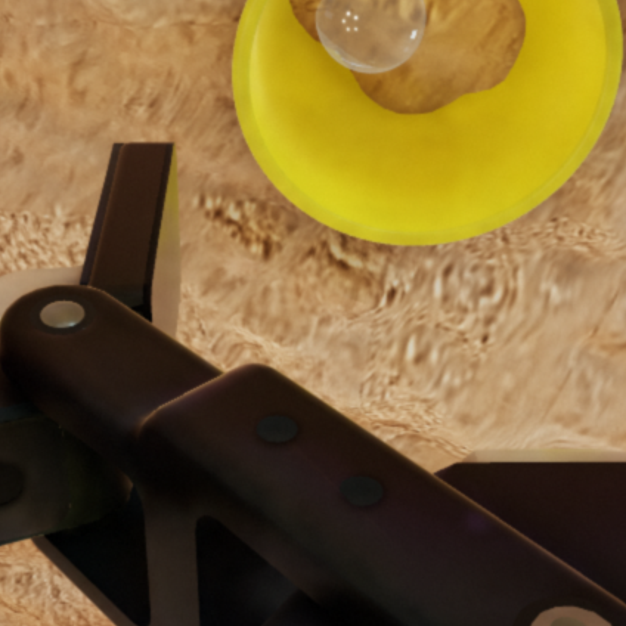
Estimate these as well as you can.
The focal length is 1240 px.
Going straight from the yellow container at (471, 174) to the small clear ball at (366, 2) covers 1.4 inches.
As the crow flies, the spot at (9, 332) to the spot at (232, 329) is 5.3 inches.
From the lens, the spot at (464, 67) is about 8.7 inches away.
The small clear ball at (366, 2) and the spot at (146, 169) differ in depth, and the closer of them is the spot at (146, 169).
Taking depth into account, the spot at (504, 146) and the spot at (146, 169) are 3.6 inches apart.
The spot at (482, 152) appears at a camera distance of 8.6 inches.
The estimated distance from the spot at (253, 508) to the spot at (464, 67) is 5.9 inches.
